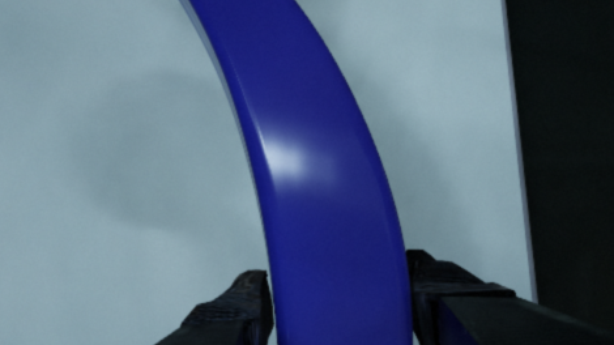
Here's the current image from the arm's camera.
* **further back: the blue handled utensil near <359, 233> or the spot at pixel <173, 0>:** the spot at pixel <173, 0>
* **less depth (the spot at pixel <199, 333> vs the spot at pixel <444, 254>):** the spot at pixel <199, 333>
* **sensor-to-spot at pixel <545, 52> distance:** 285 mm
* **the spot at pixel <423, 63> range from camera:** 269 mm
